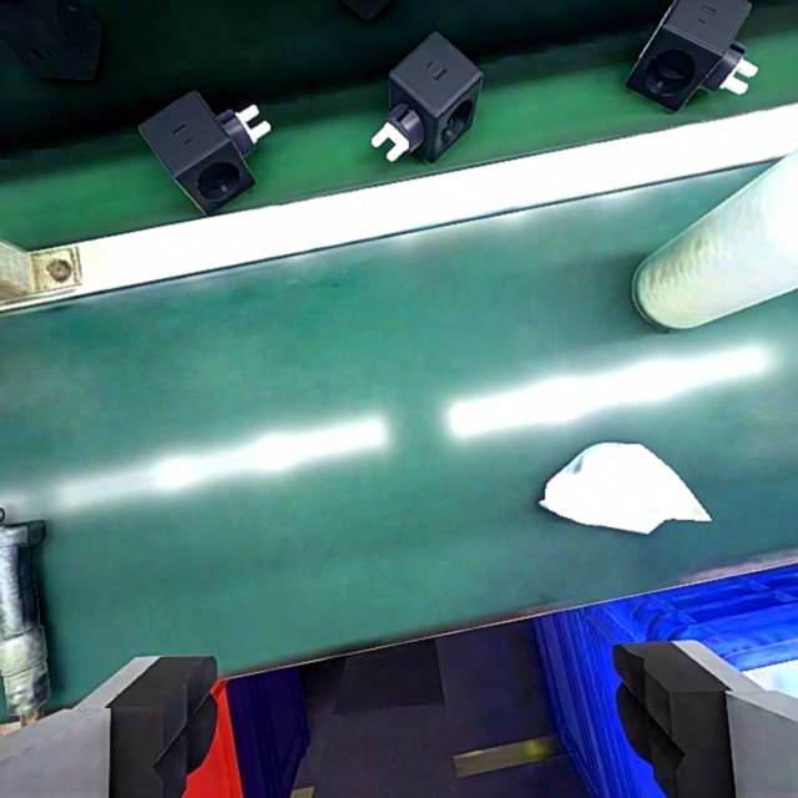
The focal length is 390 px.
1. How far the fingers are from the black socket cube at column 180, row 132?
It measures 40.2 cm.
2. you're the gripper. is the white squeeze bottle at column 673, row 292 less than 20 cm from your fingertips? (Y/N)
N
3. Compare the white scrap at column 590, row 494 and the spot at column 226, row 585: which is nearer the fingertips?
Go with the white scrap at column 590, row 494.
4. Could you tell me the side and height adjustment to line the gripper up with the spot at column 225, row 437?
Jog 16.6 cm to the left and 4.5 cm up.
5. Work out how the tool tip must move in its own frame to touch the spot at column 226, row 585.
Using the gripper's own axes, the move from the fingertips to the spot at column 226, row 585 is 16.0 cm to the left, 8.4 cm down and 26.6 cm forward.
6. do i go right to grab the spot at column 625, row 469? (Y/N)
Y
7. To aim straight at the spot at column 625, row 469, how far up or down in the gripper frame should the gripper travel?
You need 2.1 cm up.
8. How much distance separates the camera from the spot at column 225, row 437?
35.3 cm or so.
